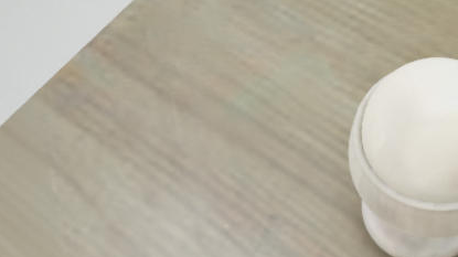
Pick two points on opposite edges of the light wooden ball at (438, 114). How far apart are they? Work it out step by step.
Real span ~ 3.8 cm
Edges: (438, 57), (438, 202)
Apparent span = 202 - 57 = 145 px
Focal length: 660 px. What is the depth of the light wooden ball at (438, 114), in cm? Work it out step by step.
Depth = focal length * real span / apparent span = 660 * 3.8 / 145 = 17.3 cm
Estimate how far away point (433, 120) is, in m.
0.16
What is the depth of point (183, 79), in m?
0.26
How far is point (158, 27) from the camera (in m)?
0.28
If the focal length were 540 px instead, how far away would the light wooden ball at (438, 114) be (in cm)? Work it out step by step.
Depth = focal length * real span / apparent span = 540 * 3.8 / 145 = 14.2 cm
